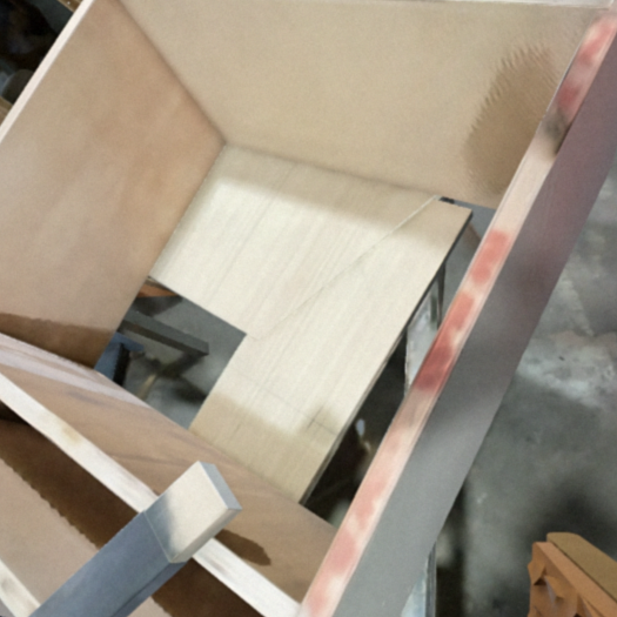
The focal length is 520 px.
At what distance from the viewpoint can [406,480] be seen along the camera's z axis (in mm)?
299

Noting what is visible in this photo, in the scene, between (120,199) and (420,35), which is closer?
(420,35)

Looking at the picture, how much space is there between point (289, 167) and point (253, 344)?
10.63 inches

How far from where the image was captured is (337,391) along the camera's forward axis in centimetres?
61.7

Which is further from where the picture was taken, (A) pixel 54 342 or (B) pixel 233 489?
(A) pixel 54 342

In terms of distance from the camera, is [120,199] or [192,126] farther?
[192,126]

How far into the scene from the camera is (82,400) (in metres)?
0.495

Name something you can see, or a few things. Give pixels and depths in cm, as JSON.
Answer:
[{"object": "light wooden board", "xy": [234, 236], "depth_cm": 75.5}, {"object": "light plywood board", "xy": [279, 428], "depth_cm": 62.5}]

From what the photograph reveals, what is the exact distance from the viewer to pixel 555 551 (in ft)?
0.219

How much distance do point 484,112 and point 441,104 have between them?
42mm

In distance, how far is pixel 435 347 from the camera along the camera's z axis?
1.000 feet

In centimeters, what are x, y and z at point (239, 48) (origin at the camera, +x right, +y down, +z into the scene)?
(-7.6, -28.5, 58.1)

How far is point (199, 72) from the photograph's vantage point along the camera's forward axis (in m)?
0.670

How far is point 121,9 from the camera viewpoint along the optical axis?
2.013 feet

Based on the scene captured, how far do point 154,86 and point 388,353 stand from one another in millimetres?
456

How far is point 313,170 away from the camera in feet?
2.451

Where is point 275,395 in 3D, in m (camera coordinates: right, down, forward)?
(-0.041, 0.108, 0.642)

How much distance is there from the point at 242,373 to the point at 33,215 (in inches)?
12.30
